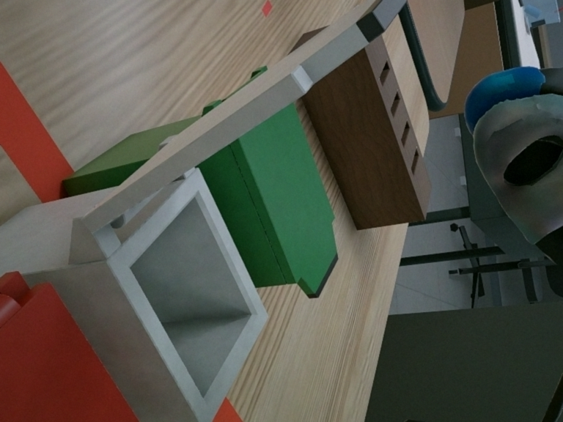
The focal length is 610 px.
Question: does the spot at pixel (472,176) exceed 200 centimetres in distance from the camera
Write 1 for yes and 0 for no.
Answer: 0

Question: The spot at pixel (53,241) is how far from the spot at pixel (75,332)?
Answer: 4.9 centimetres

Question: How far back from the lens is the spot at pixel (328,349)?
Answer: 39.3 centimetres

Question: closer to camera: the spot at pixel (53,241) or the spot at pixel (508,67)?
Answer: the spot at pixel (53,241)

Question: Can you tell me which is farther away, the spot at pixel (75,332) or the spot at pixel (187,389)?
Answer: the spot at pixel (187,389)

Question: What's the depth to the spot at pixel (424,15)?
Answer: 77.4 centimetres

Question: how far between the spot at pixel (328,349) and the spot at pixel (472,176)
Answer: 110.3 centimetres

